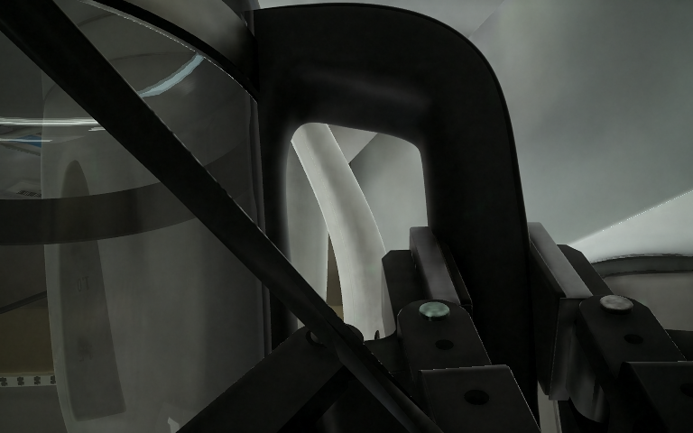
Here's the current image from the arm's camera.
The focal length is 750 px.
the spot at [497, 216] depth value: 0.154 m
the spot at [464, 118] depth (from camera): 0.161 m
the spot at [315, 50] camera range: 0.166 m
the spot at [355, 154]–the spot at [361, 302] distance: 0.268 m
